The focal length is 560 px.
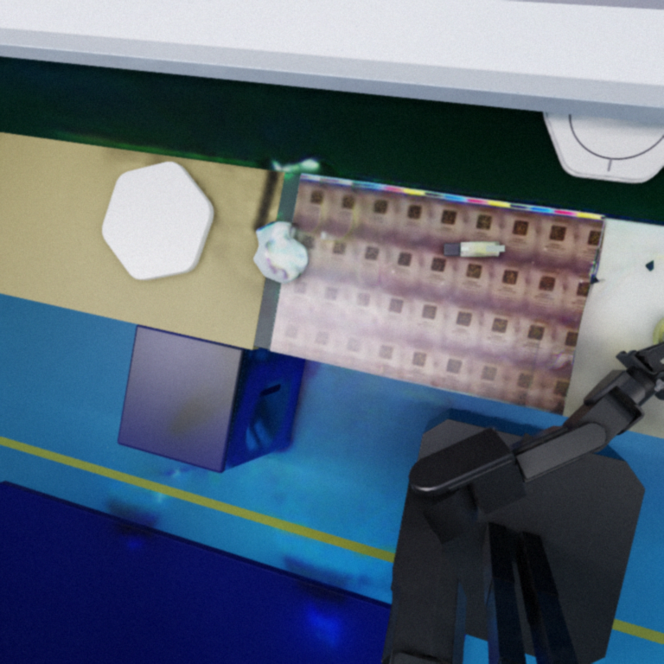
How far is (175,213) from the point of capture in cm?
118.4

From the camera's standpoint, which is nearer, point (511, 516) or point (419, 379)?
point (419, 379)

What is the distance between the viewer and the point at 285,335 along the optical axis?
1.15m

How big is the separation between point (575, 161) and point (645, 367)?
39.0 cm

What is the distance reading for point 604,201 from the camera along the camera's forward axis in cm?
101.4

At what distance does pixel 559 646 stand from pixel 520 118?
98.8 centimetres

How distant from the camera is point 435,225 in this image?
3.524 feet

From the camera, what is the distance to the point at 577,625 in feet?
5.06

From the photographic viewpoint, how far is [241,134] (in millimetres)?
1183

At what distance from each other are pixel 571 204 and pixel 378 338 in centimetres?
43.8

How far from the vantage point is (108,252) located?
1.25 meters

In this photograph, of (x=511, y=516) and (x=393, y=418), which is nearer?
(x=511, y=516)

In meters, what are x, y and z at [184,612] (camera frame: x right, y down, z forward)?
(-0.551, 1.048, 2.074)

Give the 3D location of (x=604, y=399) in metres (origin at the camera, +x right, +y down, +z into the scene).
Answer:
(0.446, 0.111, 0.907)

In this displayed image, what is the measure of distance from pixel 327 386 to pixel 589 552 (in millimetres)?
941

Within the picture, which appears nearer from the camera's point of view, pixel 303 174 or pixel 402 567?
pixel 402 567

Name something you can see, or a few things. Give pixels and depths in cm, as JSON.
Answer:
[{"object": "crumpled pale rag", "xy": [282, 262], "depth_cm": 111.0}]

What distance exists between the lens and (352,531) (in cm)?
195.1
